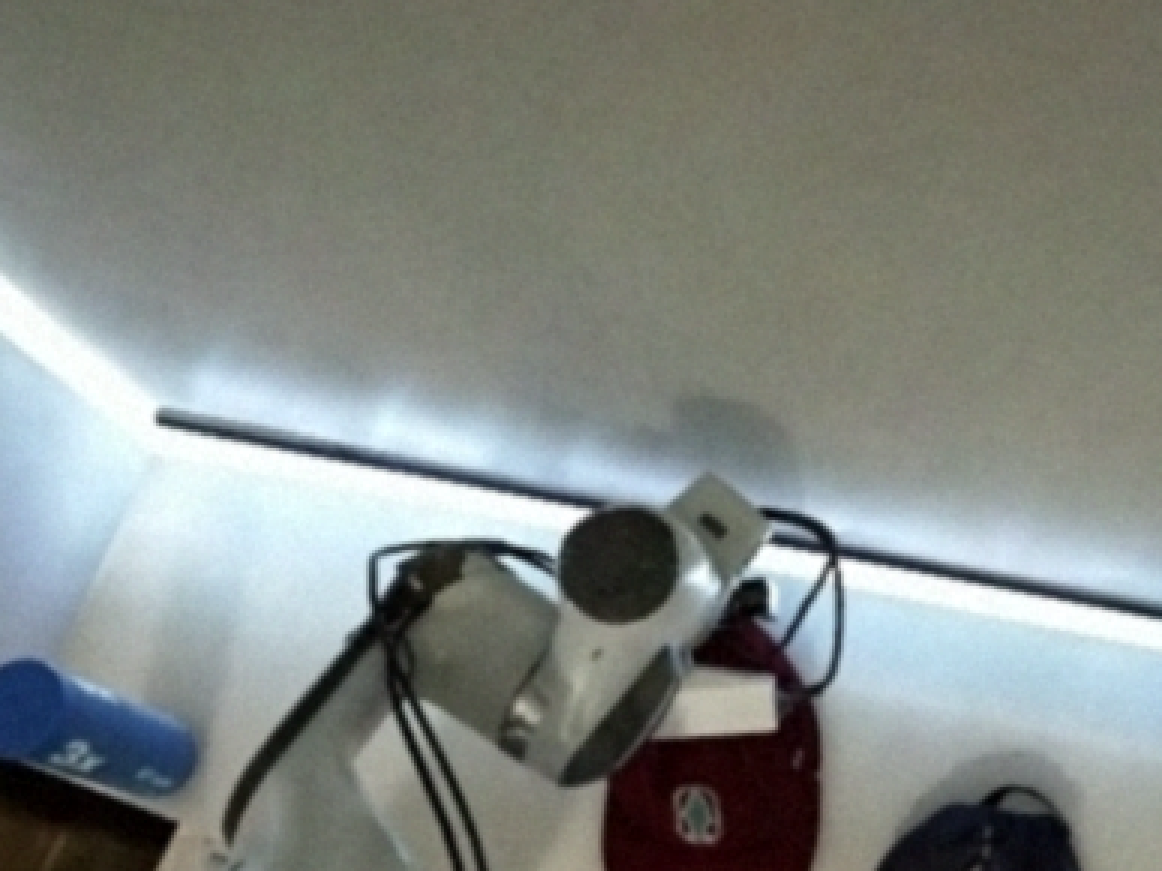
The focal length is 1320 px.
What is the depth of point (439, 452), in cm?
116.6
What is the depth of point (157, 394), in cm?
122.9
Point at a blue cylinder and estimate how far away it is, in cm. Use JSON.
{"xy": [136, 743], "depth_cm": 109.6}
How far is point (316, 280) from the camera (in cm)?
89.2
